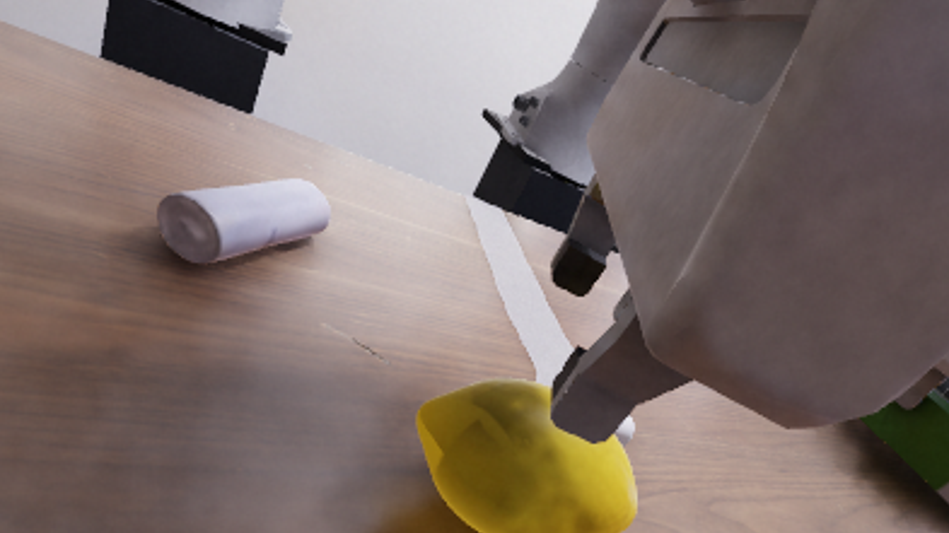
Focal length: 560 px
In the real world, how wide is the pale cylinder @ (276, 203) in mm?
33 millimetres

Report the longest visible dimension of the pale cylinder @ (276, 203). [mm]
85 millimetres

